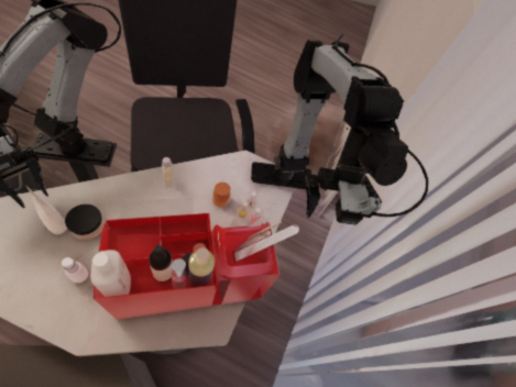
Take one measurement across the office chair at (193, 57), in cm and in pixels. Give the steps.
Real span ≈ 41.8 cm
Endpoints: (129, 64), (229, 54)
Apparent span = √((229 − 129)² + (64 − 54)²) = 100 px
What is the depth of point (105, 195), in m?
0.921
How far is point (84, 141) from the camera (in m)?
0.954
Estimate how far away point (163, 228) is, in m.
0.768
